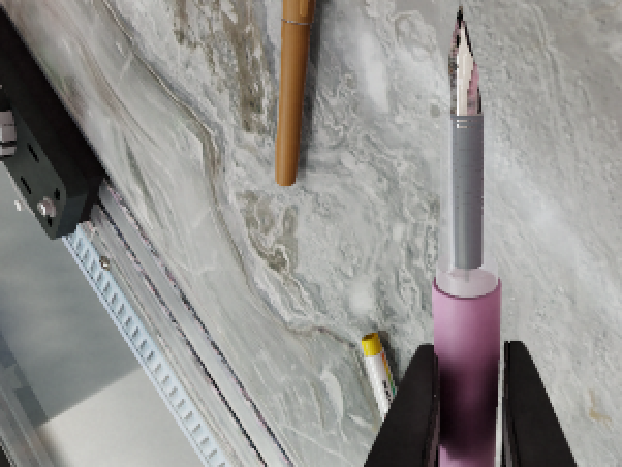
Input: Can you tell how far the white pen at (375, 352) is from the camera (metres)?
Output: 0.260m
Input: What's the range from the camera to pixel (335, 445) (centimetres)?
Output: 32.6cm
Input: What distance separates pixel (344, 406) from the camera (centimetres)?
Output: 30.7cm
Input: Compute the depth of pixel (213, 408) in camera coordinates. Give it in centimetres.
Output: 42.5cm
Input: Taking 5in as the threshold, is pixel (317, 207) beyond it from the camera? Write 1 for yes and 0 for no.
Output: 1
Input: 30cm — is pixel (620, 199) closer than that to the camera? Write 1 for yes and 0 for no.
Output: 1
